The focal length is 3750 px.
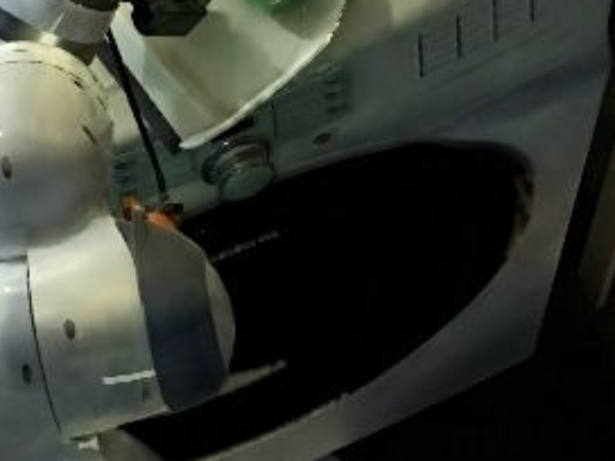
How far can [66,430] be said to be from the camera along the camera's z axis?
218.8cm

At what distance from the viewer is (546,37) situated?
3.012 m

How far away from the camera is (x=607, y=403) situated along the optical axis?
3.862m

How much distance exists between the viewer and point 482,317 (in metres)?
3.582

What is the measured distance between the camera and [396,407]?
146.76 inches

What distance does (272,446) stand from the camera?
3.645 m

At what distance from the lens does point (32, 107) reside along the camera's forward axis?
221.9 cm

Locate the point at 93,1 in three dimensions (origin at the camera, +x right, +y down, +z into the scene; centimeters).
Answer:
(-14.3, -15.3, 250.0)

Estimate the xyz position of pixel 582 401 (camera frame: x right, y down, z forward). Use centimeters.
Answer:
(28.1, 17.5, 386.2)

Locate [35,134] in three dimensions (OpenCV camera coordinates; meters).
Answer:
(-0.160, -0.056, 2.197)

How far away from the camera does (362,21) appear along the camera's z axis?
9.465ft

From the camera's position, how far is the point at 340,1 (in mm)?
2846
